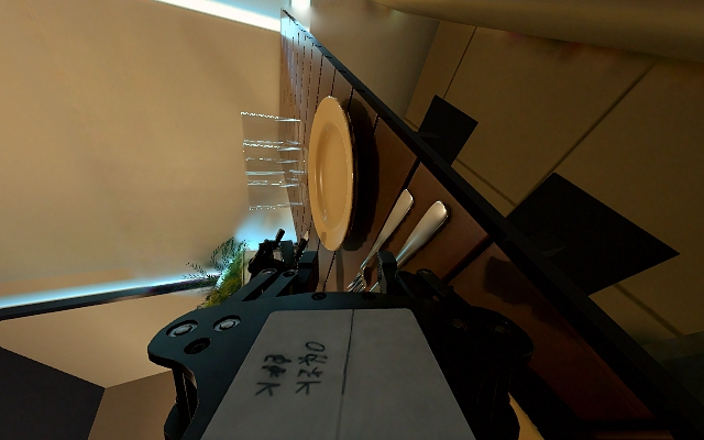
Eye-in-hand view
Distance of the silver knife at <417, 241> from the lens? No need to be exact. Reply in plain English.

The camera's distance to the silver knife at <417, 241> comes out to 7 in.

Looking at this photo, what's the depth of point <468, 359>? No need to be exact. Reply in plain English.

The image puts point <468, 359> at a depth of 2 in.

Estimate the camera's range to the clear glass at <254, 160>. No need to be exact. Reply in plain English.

From the lens, the clear glass at <254, 160> is about 19 in away.

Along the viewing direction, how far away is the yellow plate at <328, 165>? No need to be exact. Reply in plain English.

The depth of the yellow plate at <328, 165> is 15 in.

